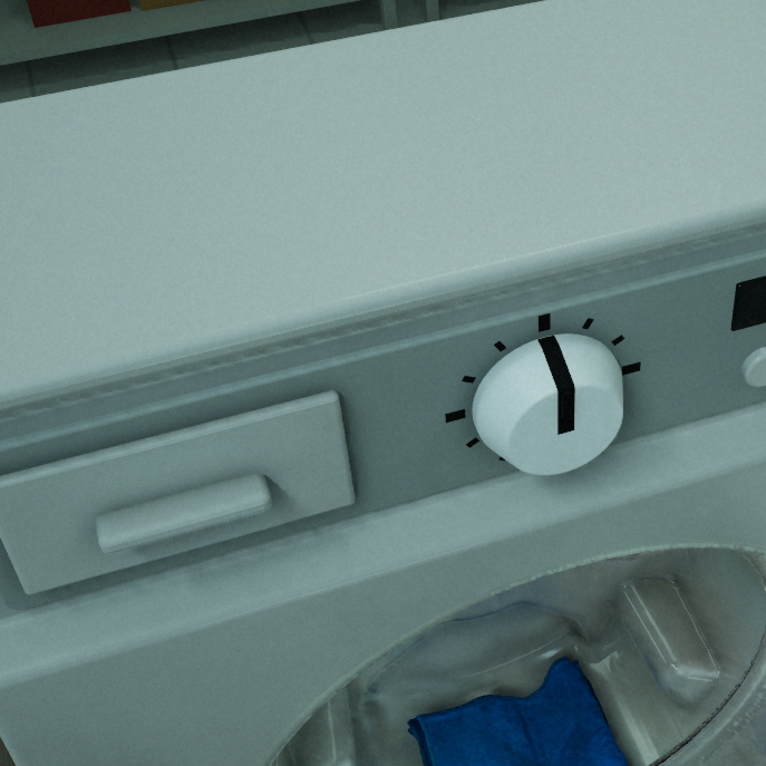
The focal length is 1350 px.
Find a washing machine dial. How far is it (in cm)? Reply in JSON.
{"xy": [577, 416], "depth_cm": 41.3}
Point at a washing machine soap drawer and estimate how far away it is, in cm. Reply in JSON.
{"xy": [116, 532], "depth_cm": 38.2}
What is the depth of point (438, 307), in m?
0.393
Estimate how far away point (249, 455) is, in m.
0.393
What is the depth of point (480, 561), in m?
0.449
